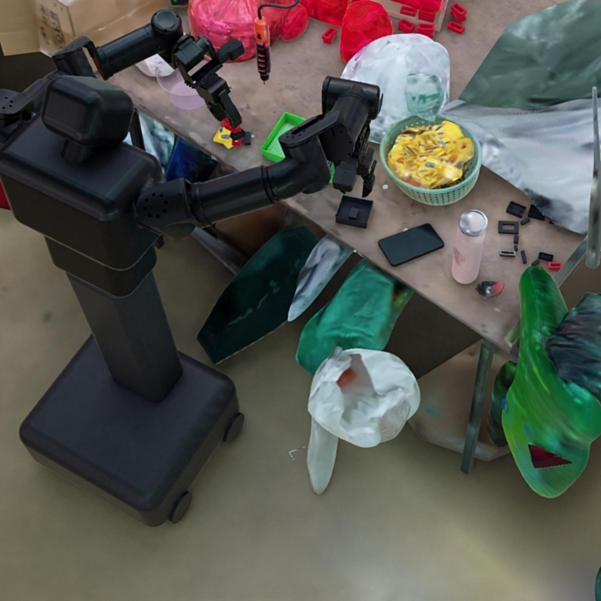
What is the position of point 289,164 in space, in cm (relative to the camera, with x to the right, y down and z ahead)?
(-2.3, -27.1, 208.7)

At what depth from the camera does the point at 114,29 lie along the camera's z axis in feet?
9.51

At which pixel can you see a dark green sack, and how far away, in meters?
(272, 285), 3.156 meters

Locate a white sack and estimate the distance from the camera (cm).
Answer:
[363, 411], 256.6 cm

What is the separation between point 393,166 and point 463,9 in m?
0.64

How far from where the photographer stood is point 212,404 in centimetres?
293.2

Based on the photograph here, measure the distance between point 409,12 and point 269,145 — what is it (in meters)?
0.60

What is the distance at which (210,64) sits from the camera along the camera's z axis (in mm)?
2664

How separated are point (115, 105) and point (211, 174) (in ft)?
4.73

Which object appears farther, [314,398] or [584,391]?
[314,398]

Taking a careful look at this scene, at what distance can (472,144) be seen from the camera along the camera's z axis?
263.9 centimetres

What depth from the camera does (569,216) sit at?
2581mm

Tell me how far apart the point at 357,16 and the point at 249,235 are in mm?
780

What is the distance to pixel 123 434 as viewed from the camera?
2891mm

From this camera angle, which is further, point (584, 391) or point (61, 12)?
point (61, 12)

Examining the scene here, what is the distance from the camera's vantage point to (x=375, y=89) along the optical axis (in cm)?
226.7

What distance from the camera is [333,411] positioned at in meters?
2.58

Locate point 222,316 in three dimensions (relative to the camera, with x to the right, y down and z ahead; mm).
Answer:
(-234, 47, 3160)

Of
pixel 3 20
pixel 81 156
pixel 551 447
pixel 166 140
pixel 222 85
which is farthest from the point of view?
pixel 166 140
